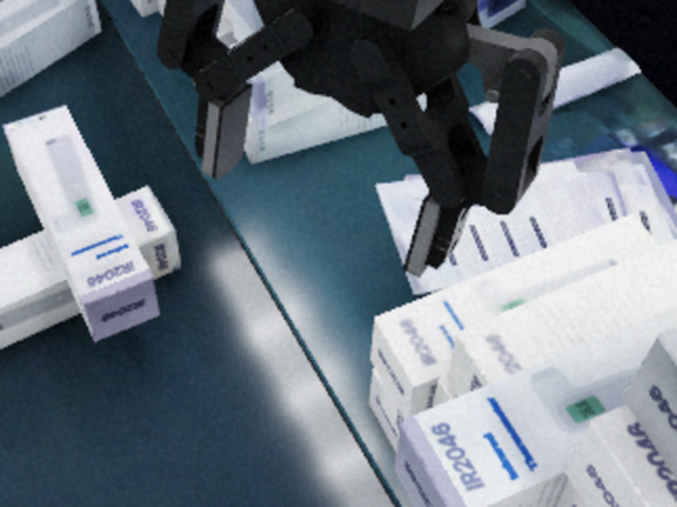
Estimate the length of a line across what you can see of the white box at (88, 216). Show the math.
Real span ≈ 4.9 cm
Edge pixels: (48, 235), (115, 205)
Span in the image = √((115 − 48)² + (235 − 205)²) = 73 px
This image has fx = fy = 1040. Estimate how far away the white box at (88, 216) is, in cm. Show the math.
Depth = focal length × real span / span in the image = 1040 × 4.9 / 73 = 69.8 cm
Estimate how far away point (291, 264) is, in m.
0.771
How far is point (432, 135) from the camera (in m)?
0.351
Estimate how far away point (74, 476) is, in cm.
69.1
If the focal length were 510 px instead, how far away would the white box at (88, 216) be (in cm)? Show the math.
Depth = focal length × real span / span in the image = 510 × 4.9 / 73 = 34.2 cm
